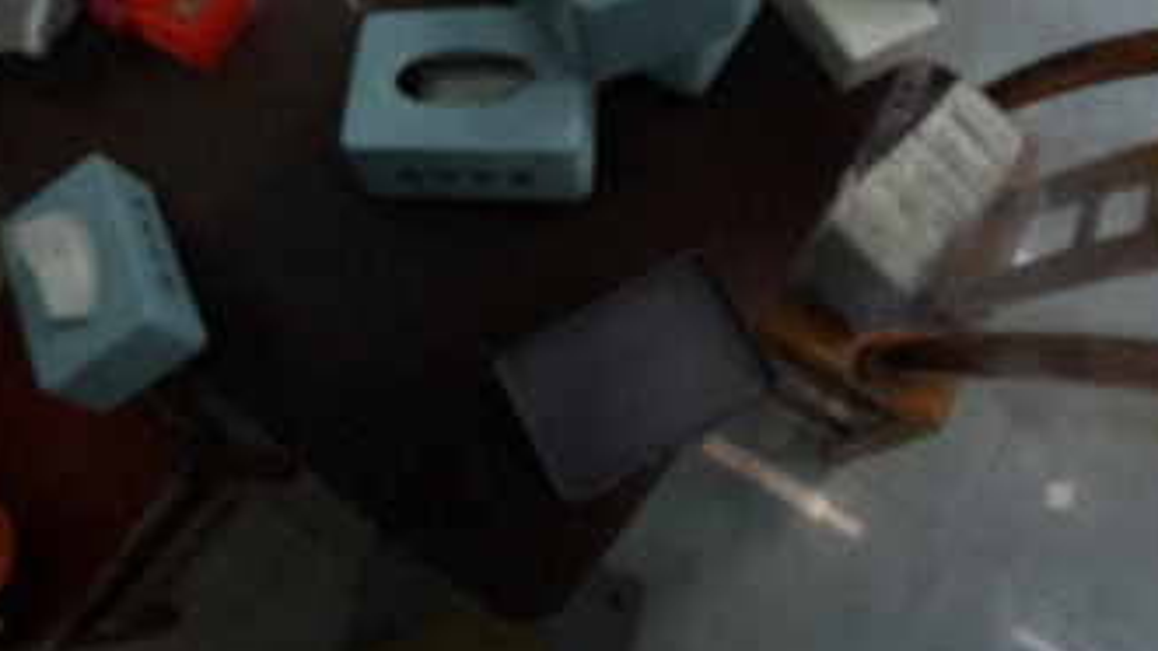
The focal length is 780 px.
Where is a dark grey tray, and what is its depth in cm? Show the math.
Position in the image: (589, 421)
Edge pixels: (528, 433), (744, 317)
Span in the image = sqrt((744 - 528)**2 + (433 - 317)**2) = 245 px
Actual span ~ 15.7 cm
Distance from the camera = focal length * actual span / span in the image = 780 * 15.7 / 245 = 50.0 cm
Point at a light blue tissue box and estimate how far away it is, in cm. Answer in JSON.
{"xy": [659, 12], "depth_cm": 41.2}
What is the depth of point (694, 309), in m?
0.487
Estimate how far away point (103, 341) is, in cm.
47.6
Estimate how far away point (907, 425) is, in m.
0.790
